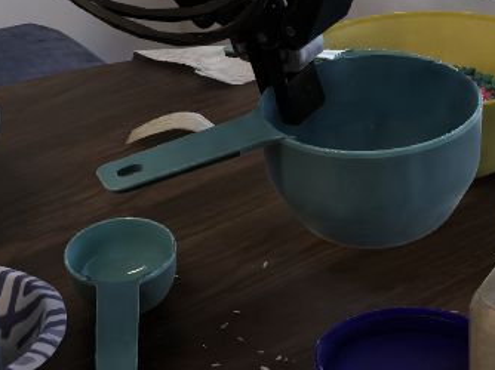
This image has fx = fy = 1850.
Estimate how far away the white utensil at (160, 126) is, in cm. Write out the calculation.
Real size ≈ 5.0 cm
Edges: (132, 132), (205, 118)
Size in pixels = √((205 − 132)² + (132 − 118)²) = 74 px
Distance = focal length × real size ÷ size in pixels = 1850 × 5.0 ÷ 74 = 125.0 cm
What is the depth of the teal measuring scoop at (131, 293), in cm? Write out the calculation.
Real size ≈ 4.8 cm
Edges: (77, 293), (167, 293)
Size in pixels = 167 − 77 = 90 px
Distance = focal length × real size ÷ size in pixels = 1850 × 4.8 ÷ 90 = 98.7 cm
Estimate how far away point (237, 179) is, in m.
1.169
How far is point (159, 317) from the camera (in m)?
1.004
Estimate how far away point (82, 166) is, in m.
1.200
